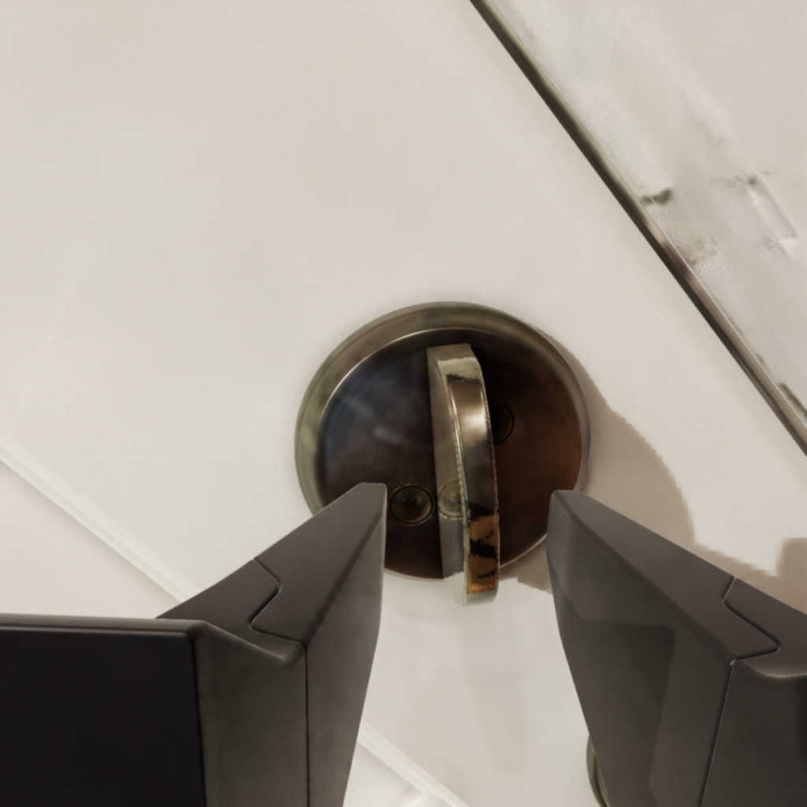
**Question:** Compute the left/right, up/down and forward/back components of the move to the spot at (401, 383), in the hand frame. [millimeters]
**Answer:** left: 11 mm; up: 11 mm; forward: 35 mm

**Question:** Compute the left/right, up/down and forward/back components of the move to the spot at (630, 176), in the hand frame. [millimeters]
**Answer:** right: 34 mm; up: 49 mm; forward: 50 mm

**Question:** Where along the depth axis is the spot at (452, 619), counting from the camera (millimeters)?
**Answer:** 170 mm

**Question:** To aim the TCP right at the spot at (452, 619), is that up or down in the image?
**Answer:** down

